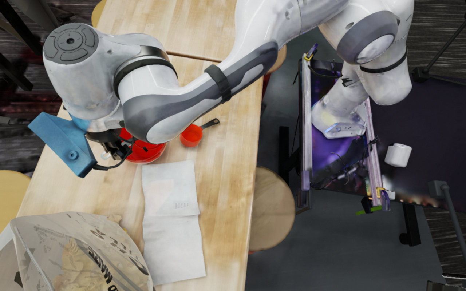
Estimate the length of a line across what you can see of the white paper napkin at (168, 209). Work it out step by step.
Actual size ~ 30.8 cm
Endpoints: (164, 163), (176, 281)
Size in the image = sqrt((176 - 164)**2 + (281 - 163)**2) = 119 px
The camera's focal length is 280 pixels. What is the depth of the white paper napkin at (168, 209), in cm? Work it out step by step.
Distance = focal length * actual size / size in the image = 280 * 30.8 / 119 = 72.5 cm
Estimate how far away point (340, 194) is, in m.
1.85
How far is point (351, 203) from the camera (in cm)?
183.3
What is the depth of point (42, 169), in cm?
75.7
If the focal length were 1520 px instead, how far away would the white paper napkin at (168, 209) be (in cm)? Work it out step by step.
Distance = focal length * actual size / size in the image = 1520 * 30.8 / 119 = 393.4 cm
